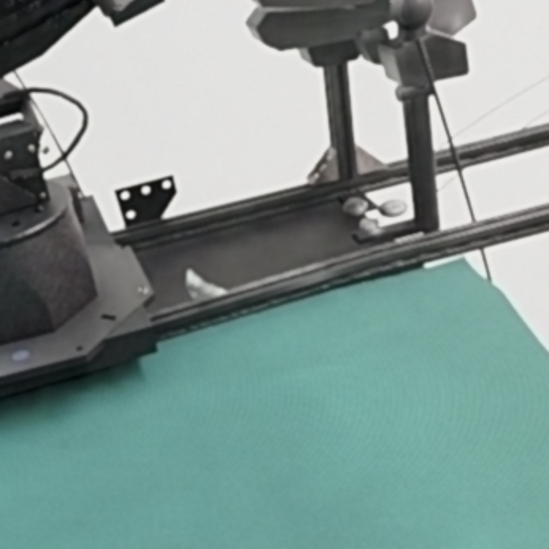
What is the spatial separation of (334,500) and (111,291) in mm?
250

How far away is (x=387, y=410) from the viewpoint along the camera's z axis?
1.861 ft

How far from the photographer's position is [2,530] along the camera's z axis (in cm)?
51.1

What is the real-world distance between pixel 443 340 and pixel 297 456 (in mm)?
150

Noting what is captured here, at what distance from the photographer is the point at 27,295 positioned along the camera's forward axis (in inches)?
23.71

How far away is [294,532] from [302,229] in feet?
1.23

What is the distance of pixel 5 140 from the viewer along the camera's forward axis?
1.983 feet

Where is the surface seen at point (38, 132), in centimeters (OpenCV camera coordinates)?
(-16.6, -10.0, 62.1)

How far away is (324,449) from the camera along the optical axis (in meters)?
0.54

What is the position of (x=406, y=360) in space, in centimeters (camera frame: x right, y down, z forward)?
(8.9, 5.8, 61.2)

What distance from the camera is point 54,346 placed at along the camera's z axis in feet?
1.98

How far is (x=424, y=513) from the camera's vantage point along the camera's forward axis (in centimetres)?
48.7

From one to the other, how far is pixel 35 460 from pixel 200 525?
0.13 meters

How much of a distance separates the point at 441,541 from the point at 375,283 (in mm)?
273

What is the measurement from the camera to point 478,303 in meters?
0.66

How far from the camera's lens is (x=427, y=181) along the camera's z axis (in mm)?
746

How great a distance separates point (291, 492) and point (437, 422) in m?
0.10

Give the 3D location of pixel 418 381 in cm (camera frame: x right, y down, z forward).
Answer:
(9.2, 6.9, 59.0)
